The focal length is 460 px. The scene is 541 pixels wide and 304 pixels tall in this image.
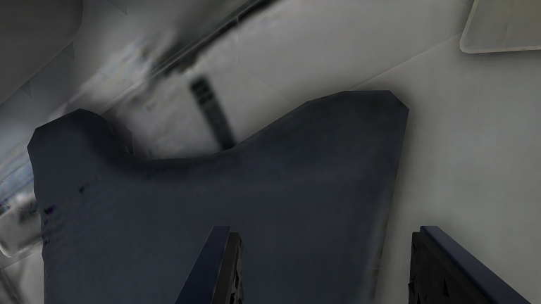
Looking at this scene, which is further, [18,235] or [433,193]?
[18,235]

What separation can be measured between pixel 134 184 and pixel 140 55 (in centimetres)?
4.1

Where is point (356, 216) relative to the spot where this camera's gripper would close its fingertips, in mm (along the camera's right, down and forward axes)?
(9, -13, 13)

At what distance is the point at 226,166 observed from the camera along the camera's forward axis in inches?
4.86

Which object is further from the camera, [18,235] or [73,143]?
[18,235]

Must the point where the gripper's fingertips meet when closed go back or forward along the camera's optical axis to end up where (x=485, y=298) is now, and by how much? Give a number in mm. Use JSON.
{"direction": "back", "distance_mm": 31}

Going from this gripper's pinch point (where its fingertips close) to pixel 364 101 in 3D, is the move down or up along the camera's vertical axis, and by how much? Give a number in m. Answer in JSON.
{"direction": "up", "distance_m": 0.041}

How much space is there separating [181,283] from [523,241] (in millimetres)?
94

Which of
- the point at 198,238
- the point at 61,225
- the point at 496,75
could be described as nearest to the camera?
the point at 496,75

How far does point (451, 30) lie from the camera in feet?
0.345

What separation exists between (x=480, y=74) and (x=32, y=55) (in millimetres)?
138

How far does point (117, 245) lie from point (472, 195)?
0.349ft

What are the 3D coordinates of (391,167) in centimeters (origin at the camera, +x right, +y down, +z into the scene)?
(2.9, 0.4, 10.9)

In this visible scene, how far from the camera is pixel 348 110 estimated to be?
0.353 feet

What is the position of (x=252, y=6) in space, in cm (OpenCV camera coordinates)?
(-0.5, -4.0, 12.7)

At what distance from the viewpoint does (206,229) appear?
5.11 inches

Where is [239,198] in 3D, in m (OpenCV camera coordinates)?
(-0.008, 0.013, 0.123)

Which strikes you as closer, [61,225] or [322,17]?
[322,17]

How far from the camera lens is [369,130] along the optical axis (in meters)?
0.106

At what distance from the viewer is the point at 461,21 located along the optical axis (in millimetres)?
104

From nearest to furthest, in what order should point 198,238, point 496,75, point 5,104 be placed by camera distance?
point 496,75 < point 198,238 < point 5,104

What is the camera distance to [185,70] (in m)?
0.142

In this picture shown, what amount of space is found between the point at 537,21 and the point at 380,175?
46 millimetres

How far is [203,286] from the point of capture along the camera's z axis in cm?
6.9

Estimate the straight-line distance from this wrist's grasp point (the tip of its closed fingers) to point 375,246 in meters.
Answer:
0.022

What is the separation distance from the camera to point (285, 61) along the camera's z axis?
0.126m

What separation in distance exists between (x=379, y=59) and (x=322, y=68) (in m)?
0.015
